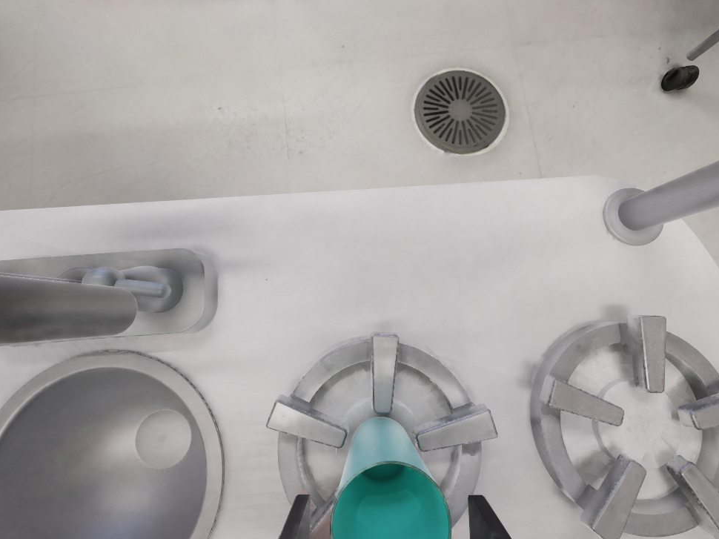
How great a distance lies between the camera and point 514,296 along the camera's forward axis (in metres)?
0.205

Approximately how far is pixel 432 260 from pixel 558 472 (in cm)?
15.7

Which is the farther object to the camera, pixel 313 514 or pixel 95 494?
pixel 95 494

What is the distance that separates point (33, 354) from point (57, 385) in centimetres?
2.8

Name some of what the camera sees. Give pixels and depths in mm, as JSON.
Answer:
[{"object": "teal cup", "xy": [388, 519], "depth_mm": 145}, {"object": "faucet spout", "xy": [41, 315], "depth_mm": 85}]

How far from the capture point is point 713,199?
0.509ft

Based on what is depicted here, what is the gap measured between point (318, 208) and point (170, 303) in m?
0.117

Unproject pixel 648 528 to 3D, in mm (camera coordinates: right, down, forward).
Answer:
(180, 161, 172)

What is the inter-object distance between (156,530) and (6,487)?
10.1 centimetres

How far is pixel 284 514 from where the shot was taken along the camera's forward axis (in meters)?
0.187

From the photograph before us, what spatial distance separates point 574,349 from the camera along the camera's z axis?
0.618 feet

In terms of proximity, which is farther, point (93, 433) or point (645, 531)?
point (93, 433)

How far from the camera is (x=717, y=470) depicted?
176 millimetres

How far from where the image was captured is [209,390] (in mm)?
199

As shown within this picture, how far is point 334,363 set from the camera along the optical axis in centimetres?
18.9

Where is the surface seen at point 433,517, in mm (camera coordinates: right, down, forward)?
(34, 112, 128)

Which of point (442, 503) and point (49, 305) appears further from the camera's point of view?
point (442, 503)

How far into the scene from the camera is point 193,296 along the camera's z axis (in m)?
0.193
